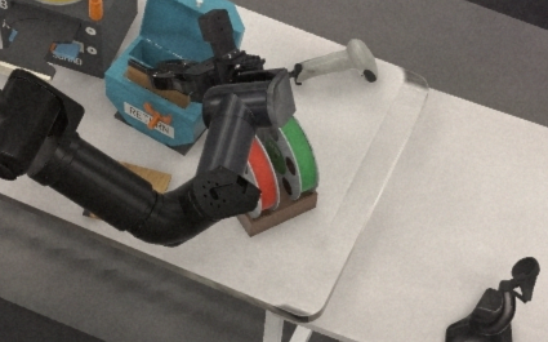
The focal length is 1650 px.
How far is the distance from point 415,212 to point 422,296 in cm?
18.2

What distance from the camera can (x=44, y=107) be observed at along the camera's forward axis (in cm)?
233.9

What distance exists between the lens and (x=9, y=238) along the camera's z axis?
383.7cm

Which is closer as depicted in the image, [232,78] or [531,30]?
[232,78]

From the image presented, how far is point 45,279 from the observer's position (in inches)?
148.79

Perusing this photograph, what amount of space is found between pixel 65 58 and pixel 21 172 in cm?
85.1

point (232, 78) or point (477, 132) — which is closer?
point (232, 78)

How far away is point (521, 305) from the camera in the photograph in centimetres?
298.5

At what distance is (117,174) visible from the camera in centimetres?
239.1

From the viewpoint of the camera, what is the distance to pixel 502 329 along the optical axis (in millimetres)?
2888

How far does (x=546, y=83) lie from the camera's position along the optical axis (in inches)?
165.34

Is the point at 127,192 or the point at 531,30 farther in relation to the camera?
the point at 531,30

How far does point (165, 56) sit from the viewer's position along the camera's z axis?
120.91 inches

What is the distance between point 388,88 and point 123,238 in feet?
2.010

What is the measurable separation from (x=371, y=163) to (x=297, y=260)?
260mm

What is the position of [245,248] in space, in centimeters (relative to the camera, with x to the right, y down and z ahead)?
(-5.1, 13.9, 296.9)

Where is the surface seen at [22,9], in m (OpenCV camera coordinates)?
(-0.469, -0.301, 3.078)

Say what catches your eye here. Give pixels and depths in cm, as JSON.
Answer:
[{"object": "black scanner stand", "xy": [494, 310], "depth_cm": 294.9}]
